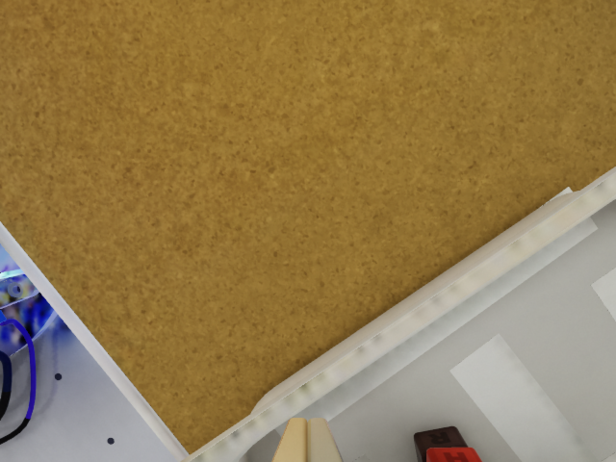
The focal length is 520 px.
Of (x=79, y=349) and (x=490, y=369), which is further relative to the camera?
(x=79, y=349)

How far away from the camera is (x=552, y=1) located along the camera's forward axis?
369mm

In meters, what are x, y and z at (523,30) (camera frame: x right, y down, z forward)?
(0.155, -0.145, 0.371)

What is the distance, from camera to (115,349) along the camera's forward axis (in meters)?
0.394

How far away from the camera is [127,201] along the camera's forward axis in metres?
0.383

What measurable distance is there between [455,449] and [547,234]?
16.8 cm

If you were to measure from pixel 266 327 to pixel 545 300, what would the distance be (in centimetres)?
21.1

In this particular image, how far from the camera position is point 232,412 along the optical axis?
0.398 metres

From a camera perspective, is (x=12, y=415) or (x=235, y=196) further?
(x=12, y=415)

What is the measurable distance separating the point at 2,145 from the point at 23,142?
0.052 feet

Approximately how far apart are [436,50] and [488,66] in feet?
0.130

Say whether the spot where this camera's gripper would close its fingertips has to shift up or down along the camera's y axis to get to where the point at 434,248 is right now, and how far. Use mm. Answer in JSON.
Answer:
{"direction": "up", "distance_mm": 60}

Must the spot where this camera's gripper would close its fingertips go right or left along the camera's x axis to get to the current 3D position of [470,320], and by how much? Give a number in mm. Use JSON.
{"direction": "right", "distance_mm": 122}

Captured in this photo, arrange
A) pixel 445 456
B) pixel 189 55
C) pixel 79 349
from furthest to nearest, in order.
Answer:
1. pixel 79 349
2. pixel 189 55
3. pixel 445 456

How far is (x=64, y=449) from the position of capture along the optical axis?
2.014 feet

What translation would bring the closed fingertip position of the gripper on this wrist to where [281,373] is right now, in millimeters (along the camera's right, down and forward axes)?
(-20, 36, 214)

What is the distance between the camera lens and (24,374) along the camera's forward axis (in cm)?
60.6

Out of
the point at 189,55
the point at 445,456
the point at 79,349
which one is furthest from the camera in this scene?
the point at 79,349

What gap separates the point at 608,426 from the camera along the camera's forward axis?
0.395 m

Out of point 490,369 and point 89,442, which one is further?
point 89,442

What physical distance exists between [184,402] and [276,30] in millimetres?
288

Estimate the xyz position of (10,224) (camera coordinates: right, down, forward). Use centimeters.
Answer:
(-22.3, -0.5, 38.5)

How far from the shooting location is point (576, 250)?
38.3 cm

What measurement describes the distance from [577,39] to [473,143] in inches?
4.11

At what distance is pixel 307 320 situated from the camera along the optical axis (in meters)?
0.391

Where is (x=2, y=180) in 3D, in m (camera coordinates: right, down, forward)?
(-0.227, -0.037, 0.382)

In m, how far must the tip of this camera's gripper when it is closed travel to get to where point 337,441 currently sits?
0.234
